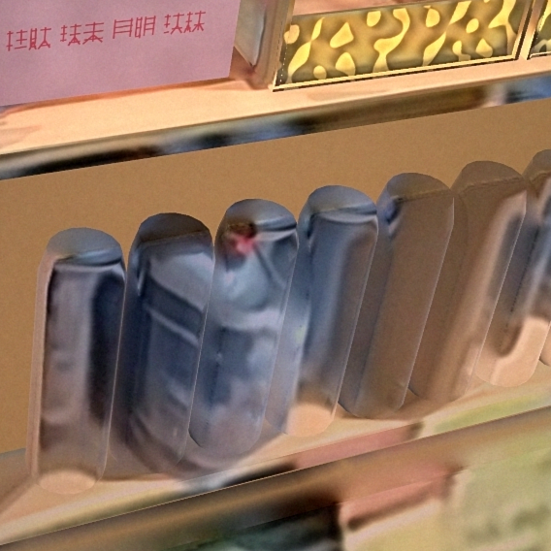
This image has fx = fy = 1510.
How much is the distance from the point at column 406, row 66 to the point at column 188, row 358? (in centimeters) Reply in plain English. I get 27.2cm.
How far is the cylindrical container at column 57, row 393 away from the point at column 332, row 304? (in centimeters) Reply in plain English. They're about 22.5cm apart.
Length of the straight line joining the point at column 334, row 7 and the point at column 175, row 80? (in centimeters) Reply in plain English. That's roughly 17.4cm.
